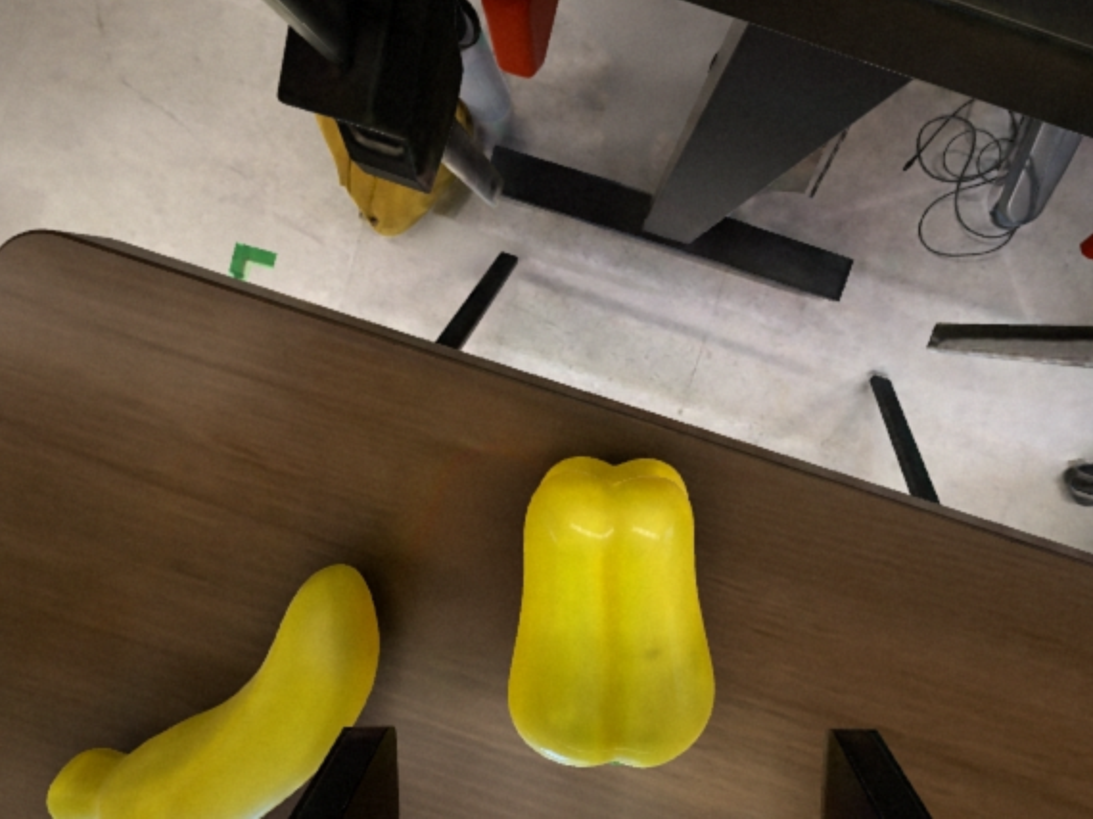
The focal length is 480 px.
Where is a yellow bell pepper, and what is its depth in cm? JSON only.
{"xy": [606, 530], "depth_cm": 9.7}
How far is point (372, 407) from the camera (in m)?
0.130
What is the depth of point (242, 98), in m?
0.790
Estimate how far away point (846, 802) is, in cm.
6.8
